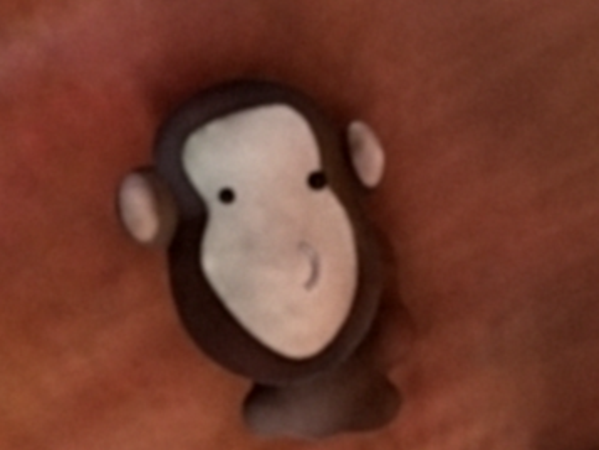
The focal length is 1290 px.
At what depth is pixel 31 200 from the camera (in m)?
0.228

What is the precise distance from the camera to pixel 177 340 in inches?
9.17

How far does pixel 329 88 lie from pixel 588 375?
70mm

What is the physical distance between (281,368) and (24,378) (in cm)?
6.0

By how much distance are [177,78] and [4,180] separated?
36 mm

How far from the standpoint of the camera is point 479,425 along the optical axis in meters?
0.233

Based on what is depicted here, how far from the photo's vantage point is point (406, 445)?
0.235 metres

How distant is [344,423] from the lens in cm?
21.0

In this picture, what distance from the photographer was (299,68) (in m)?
0.219

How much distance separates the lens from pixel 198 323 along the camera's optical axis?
19.8 centimetres

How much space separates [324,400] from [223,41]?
0.205 ft

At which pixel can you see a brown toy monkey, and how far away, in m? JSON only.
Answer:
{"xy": [239, 215], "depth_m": 0.196}

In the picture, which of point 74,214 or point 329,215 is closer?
point 329,215

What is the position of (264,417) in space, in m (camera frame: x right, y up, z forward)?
(-0.006, -0.031, 0.207)

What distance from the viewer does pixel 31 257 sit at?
231 mm

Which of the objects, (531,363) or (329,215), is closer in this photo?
(329,215)

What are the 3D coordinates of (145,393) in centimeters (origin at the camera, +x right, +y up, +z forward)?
(-2.8, -3.1, 23.6)
